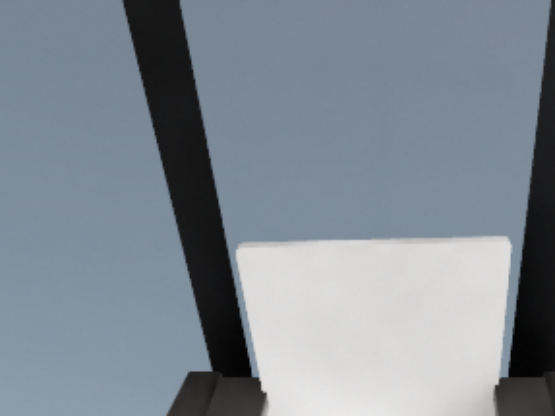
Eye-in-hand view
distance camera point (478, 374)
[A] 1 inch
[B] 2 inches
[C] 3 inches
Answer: [C] 3 inches
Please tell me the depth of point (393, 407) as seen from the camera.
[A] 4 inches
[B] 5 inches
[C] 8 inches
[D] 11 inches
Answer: [A] 4 inches
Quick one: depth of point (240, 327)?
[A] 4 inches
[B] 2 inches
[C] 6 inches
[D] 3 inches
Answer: [A] 4 inches
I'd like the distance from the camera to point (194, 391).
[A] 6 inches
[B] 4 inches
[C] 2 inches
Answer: [B] 4 inches
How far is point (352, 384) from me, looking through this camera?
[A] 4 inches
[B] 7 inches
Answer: [A] 4 inches
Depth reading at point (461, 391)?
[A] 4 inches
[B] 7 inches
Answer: [A] 4 inches
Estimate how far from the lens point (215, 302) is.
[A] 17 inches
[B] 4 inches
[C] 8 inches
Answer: [B] 4 inches
